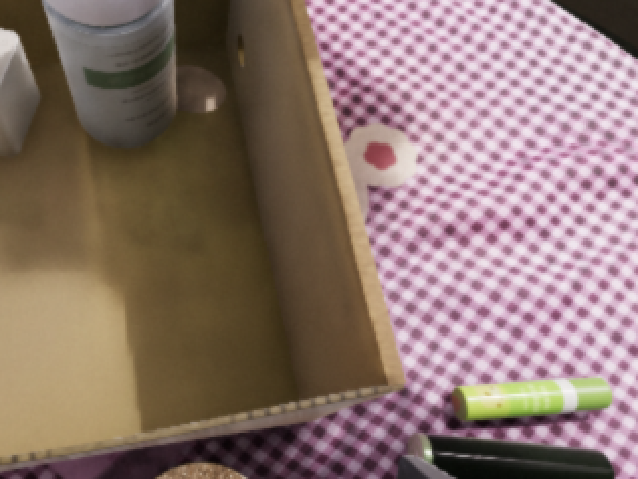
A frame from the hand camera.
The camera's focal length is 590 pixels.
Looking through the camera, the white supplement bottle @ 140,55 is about 22 cm away.
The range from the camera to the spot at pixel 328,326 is 20 cm.
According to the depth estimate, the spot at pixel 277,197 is 25 cm from the camera.
